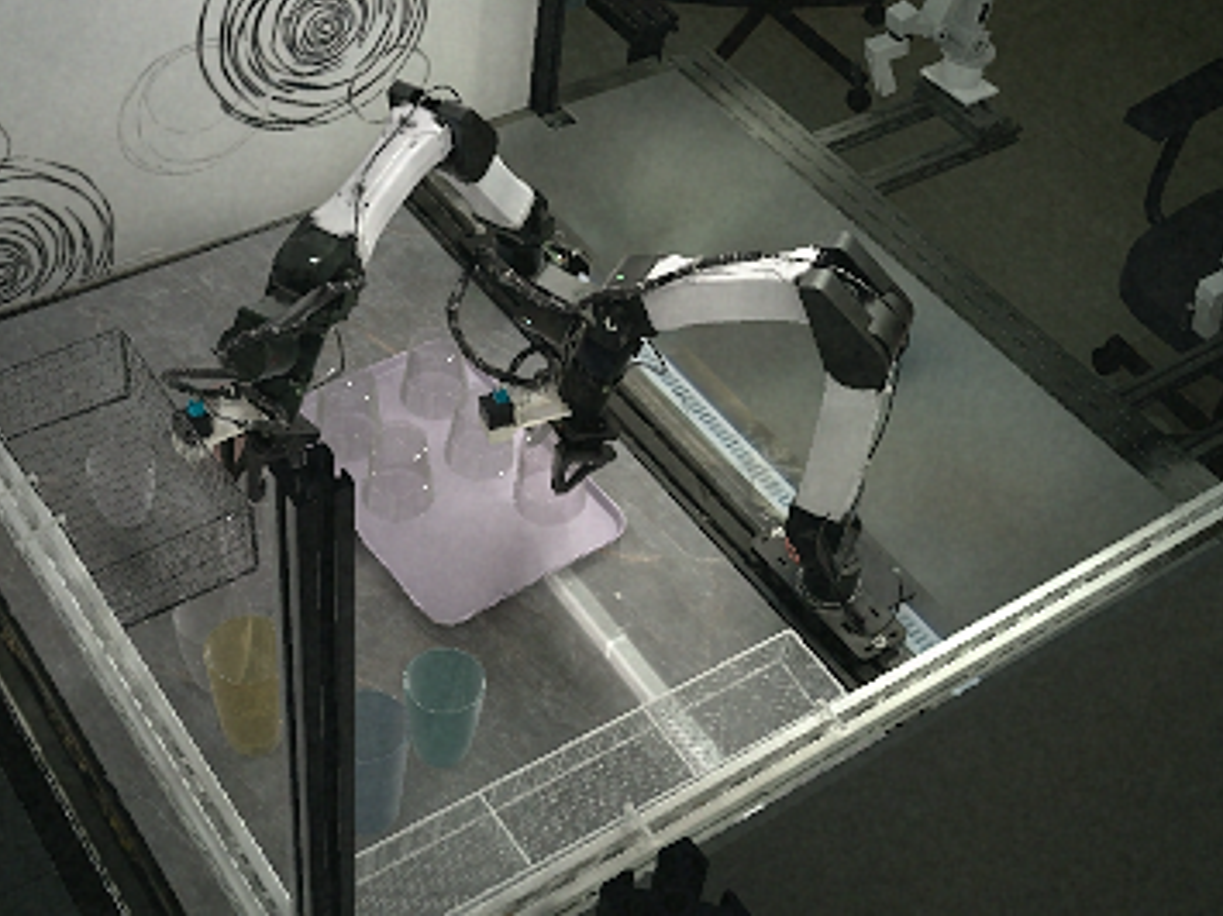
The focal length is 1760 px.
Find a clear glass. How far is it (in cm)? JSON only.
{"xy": [387, 470], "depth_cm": 193.0}
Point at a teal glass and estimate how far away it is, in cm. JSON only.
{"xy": [442, 704], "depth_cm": 178.2}
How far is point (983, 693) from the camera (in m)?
0.73
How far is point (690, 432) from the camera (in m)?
2.12
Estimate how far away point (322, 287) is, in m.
1.70
